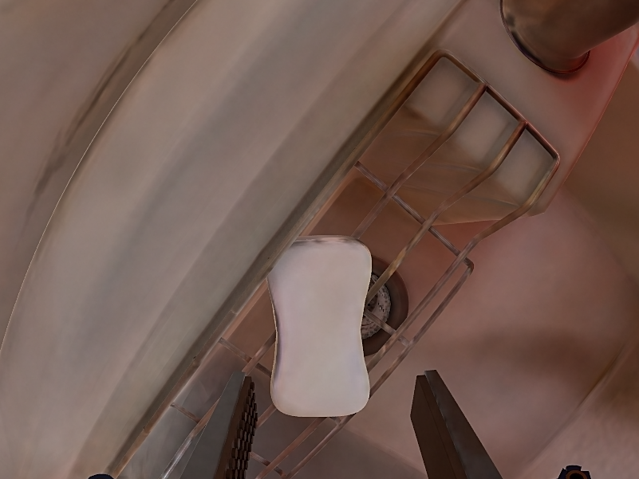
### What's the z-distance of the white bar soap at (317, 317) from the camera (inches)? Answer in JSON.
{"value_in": 6.4}

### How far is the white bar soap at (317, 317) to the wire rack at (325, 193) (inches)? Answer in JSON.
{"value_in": 2.2}

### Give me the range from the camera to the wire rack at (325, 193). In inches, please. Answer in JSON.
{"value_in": 5.7}

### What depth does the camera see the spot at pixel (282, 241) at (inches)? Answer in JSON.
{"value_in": 5.8}

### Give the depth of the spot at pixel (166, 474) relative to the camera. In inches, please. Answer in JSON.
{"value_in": 6.6}

